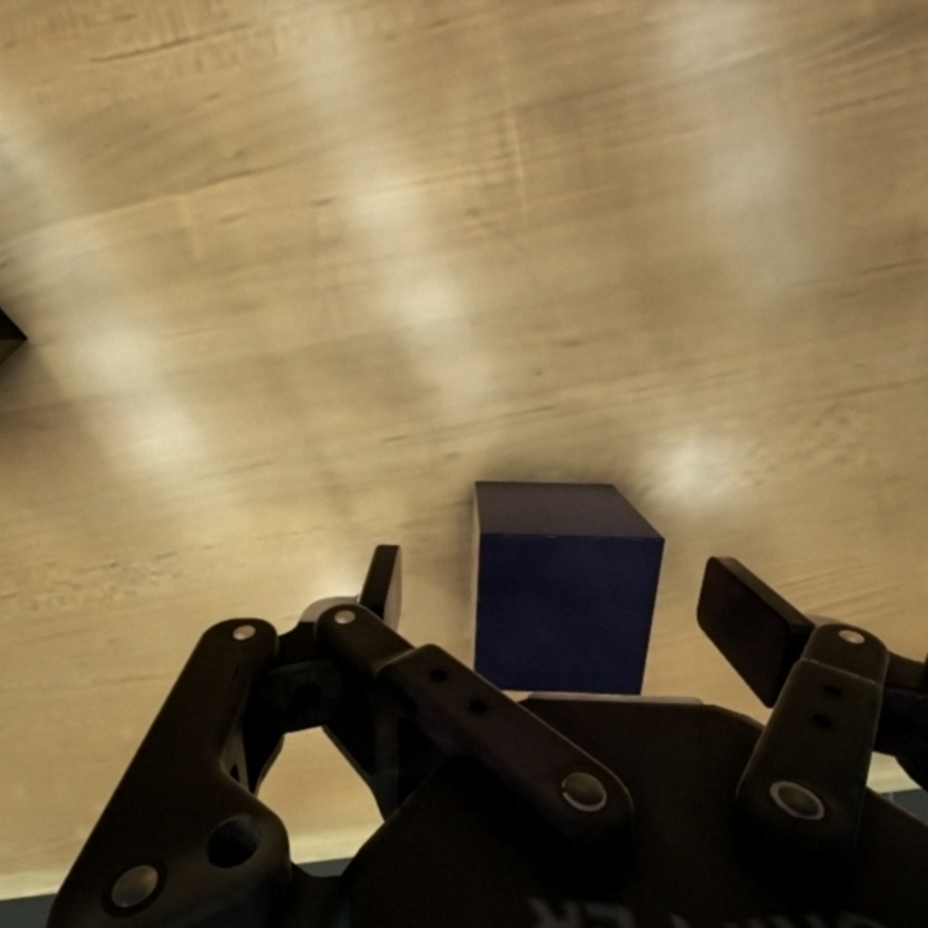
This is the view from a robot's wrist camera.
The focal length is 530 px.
Prompt: How far forward must the end effector still travel before its fingertips draw level with point [170, 24]?
Response: 33 mm in the pointing direction.

Prompt: How much distance separates the camera from point [592, 464]?
Response: Roughly 186 mm from the viewpoint.

Prompt: Point [170, 24] on the left side of the tool?
Response: Yes.

Prompt: In this image, how far are the gripper's fingertips from point [915, 147]?
Response: approx 161 mm

Prompt: Based on the wrist camera image, which vertical direction must the end effector shift to point directly at point [592, 464]?
Response: Move the hand up.

